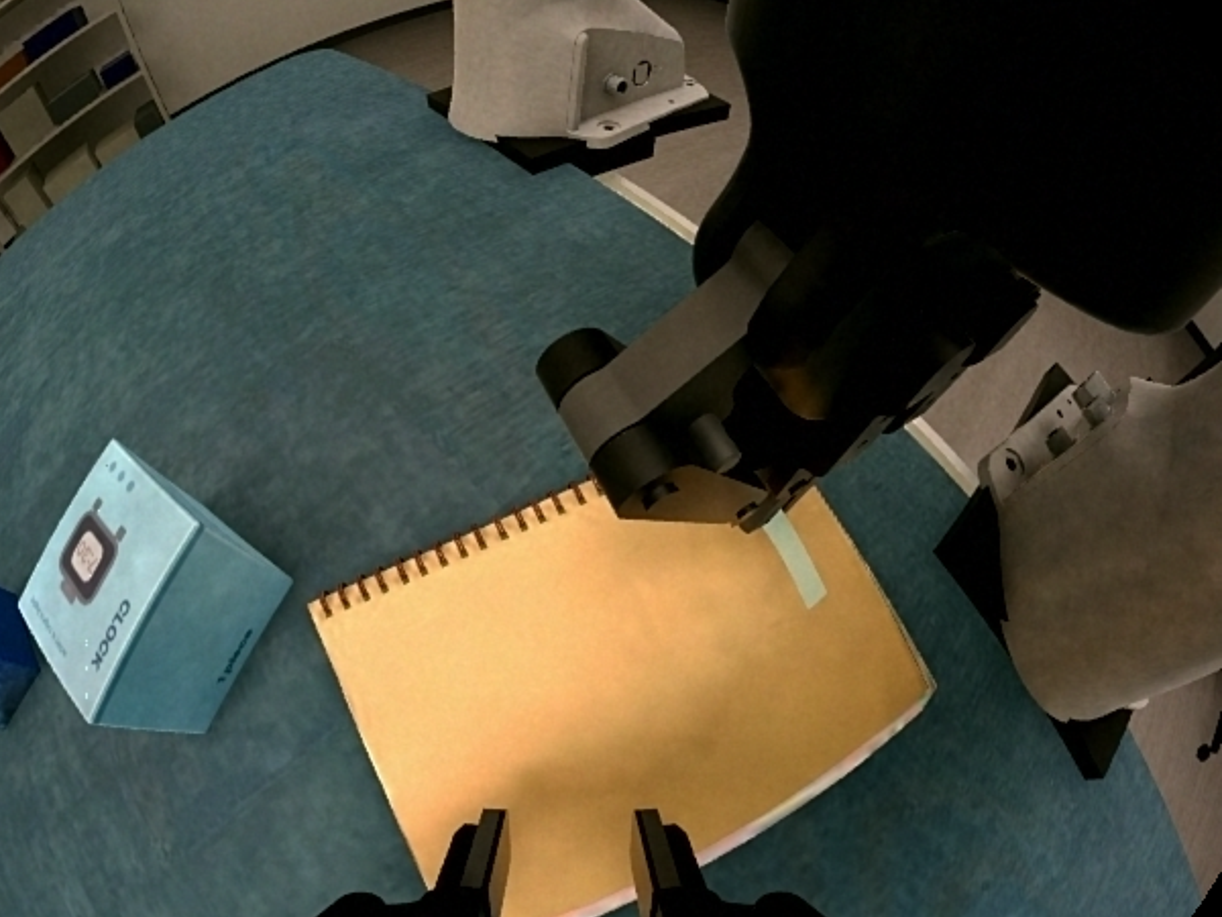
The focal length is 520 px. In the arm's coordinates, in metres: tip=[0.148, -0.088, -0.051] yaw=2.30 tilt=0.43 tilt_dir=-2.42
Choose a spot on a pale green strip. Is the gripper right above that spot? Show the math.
Pale green strip: pixel (793, 551)
Going straight down, the gripper lands at: (570, 821)
Offset right in the image ≈ 0.065 m
Offset up in the image ≈ 0.084 m
Image right, in the arm's axes = (cos(yaw), sin(yaw)) = (cos(2.30), sin(2.30)) = (-0.666, 0.746)
Image up, in the arm's axes = (-sin(yaw), cos(yaw)) = (-0.746, -0.666)
Move = offset right × image right + offset up × image up = 0.065 × (-0.666, 0.746) + 0.084 × (-0.746, -0.666) = (-0.106, -0.007) m
New position = tip + move = (0.148, -0.088) + (-0.106, -0.007) = (0.042, -0.095) m
Distance to move = √((-0.106)² + (-0.007)²) = 0.106 m
Lined up (within 0.02 m)? 0.106 ≥ 0.02, so no
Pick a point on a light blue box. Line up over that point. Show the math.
Light blue box: pixel (192, 596)
Going straight down, the gripper lands at: (570, 821)
Offset right in the image ≈ -0.127 m
Offset up in the image ≈ 0.065 m
Image right, in the arm's axes = (cos(yaw), sin(yaw)) = (cos(2.30), sin(2.30)) = (-0.666, 0.746)
Image up, in the arm's axes = (-sin(yaw), cos(yaw)) = (-0.746, -0.666)
Move = offset right × image right + offset up × image up = -0.127 × (-0.666, 0.746) + 0.065 × (-0.746, -0.666) = (0.036, -0.138) m
New position = tip + move = (0.148, -0.088) + (0.036, -0.138) = (0.184, -0.226) m
Distance to move = √(0.036² + (-0.138)²) = 0.143 m
Lined up already (within 0.02 m)? 0.143 ≥ 0.02, so no
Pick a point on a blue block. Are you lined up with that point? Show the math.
Blue block: pixel (13, 651)
Going straight down, the gripper lands at: (570, 821)
Offset right in the image ≈ -0.296 m
Offset up in the image ≈ 0.023 m
Image right, in the arm's axes = (cos(yaw), sin(yaw)) = (cos(2.30), sin(2.30)) = (-0.666, 0.746)
Image up, in the arm's axes = (-sin(yaw), cos(yaw)) = (-0.746, -0.666)
Move = offset right × image right + offset up × image up = -0.296 × (-0.666, 0.746) + 0.023 × (-0.746, -0.666) = (0.180, -0.236) m
New position = tip + move = (0.148, -0.088) + (0.180, -0.236) = (0.328, -0.324) m
Distance to move = √(0.180² + (-0.236)²) = 0.297 m
Lined up (within 0.02 m)? 0.297 ≥ 0.02, so no
